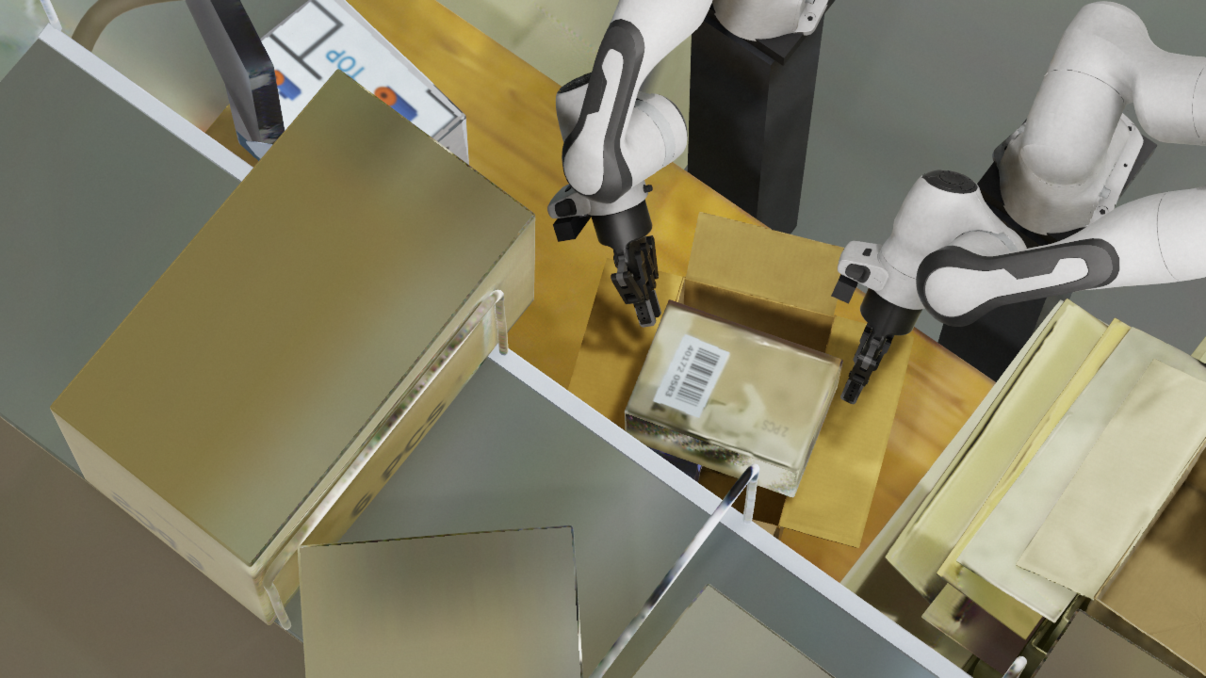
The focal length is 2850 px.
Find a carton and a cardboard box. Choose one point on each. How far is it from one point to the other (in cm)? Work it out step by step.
Carton: pixel (981, 591), depth ≈ 368.4 cm
Cardboard box: pixel (740, 391), depth ≈ 373.0 cm
Difference in the image plane ≈ 40.4 cm
Depth difference = 373.0 − 368.4 = 4.6 cm
Straight-line distance = √(difference in the image plane² + depth difference²) = √(40.4² + 4.6²) = 40.7 cm
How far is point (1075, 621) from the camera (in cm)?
302.5
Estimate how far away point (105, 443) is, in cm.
310.9
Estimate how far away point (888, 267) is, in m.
3.644
